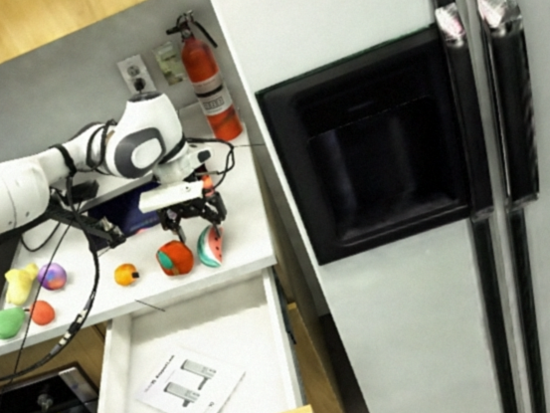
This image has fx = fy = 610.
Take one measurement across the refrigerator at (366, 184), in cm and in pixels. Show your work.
Physical size ≈ 31.1 cm
Endpoints: (292, 213), (484, 139)
Size in pixels = sqrt((484 - 292)^2 + (213 - 139)^2) = 206 px
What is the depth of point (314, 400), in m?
1.601
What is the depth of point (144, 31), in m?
1.613
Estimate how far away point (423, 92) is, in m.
0.899
